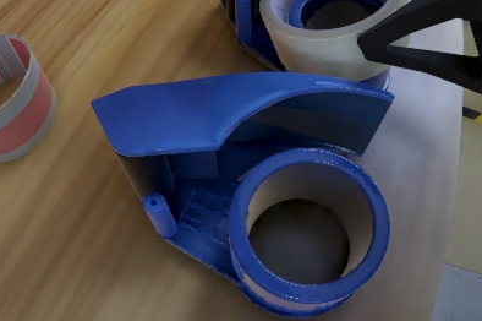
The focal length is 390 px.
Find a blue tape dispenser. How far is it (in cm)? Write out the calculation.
Location: (306, 119)
Edges: (236, 285), (243, 73)
Apparent size = sqrt((243 - 236)**2 + (285 - 73)**2) = 212 px
Real size ~ 10.9 cm
Depth = focal length * real size / apparent size = 390 * 10.9 / 212 = 20.1 cm
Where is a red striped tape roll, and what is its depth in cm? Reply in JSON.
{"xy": [22, 131], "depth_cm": 22.6}
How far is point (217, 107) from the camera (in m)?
0.181
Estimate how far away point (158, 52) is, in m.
0.289
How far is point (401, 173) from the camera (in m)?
0.226
